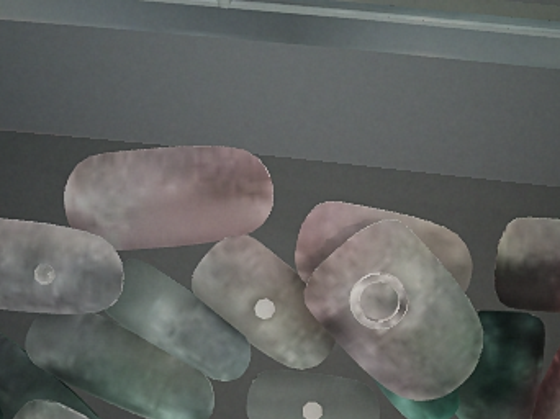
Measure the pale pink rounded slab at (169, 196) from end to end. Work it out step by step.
Physical size: about 2.4 cm
Endpoints: (65, 205), (273, 189)
Size in pixels = sqrt((273 - 65)^2 + (205 - 189)^2) = 209 px
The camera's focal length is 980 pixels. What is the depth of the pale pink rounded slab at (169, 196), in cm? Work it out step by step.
Distance from the camera = focal length * physical size / size in pixels = 980 * 2.4 / 209 = 11.3 cm
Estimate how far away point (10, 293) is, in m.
0.11
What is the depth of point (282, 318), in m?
0.11
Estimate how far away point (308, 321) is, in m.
0.11
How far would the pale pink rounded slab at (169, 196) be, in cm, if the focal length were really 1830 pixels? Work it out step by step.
Distance from the camera = focal length * physical size / size in pixels = 1830 * 2.4 / 209 = 21.0 cm
